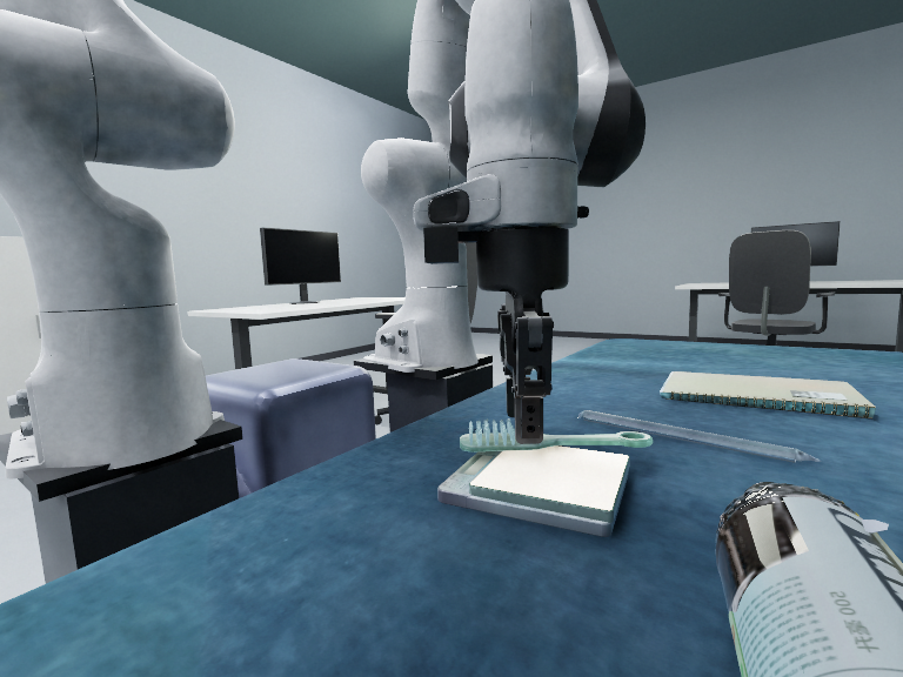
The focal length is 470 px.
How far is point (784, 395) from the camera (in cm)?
55.9
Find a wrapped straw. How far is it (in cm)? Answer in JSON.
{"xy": [647, 427], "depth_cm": 47.4}
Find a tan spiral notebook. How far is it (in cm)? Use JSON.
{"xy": [828, 401], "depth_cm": 52.6}
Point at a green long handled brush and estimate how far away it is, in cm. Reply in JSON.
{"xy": [488, 444], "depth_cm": 39.7}
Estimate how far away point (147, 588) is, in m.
0.261
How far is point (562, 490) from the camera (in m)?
0.323
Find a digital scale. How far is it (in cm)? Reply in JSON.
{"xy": [495, 487], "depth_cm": 33.2}
